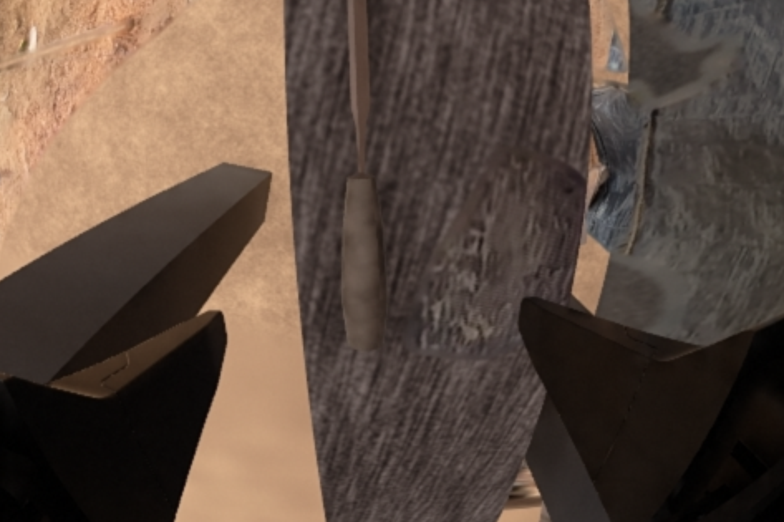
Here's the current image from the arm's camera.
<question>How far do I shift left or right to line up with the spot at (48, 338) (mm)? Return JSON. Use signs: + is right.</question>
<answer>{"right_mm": -247}</answer>
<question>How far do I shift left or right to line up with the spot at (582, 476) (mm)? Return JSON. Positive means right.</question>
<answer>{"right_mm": 228}</answer>
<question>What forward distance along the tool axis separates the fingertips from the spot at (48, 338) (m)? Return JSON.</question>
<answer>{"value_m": 0.118}</answer>
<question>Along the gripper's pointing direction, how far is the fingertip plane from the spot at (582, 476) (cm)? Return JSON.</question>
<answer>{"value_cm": 10.8}</answer>
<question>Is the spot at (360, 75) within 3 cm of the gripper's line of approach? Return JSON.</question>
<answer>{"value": false}</answer>
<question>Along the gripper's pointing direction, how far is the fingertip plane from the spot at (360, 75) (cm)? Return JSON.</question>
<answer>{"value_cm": 6.9}</answer>
